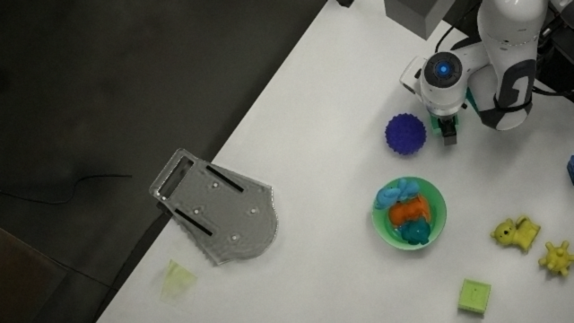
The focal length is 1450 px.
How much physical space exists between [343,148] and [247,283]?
0.347 m

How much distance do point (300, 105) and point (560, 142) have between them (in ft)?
1.803

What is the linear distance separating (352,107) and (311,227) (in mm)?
271

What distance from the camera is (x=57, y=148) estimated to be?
3.895m

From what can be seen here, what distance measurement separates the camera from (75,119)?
3.908 m

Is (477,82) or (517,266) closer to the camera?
(477,82)

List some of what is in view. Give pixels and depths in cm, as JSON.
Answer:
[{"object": "teal toy", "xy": [413, 229], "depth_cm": 292.0}, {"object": "yellow microbe shaped toy", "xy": [555, 262], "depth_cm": 289.2}, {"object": "purple ball", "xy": [405, 137], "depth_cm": 295.4}, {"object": "yellow animal figurine", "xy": [503, 230], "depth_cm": 293.1}, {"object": "light blue toy", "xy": [385, 196], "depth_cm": 289.9}, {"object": "sticky note", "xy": [185, 293], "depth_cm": 301.2}]

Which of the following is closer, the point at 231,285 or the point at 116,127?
the point at 231,285

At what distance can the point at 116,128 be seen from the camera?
389.0cm

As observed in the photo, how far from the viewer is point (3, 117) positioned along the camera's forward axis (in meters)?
3.933

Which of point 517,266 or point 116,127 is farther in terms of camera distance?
point 116,127

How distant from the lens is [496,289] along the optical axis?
294.5 centimetres

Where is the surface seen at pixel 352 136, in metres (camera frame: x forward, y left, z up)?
(3.051, -0.137, 0.052)

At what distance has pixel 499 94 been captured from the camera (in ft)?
8.568

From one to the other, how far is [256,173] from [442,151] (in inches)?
15.40

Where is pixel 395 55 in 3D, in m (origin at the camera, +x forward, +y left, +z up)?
(3.081, -0.231, 0.225)

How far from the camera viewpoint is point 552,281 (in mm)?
2937

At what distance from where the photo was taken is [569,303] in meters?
2.923
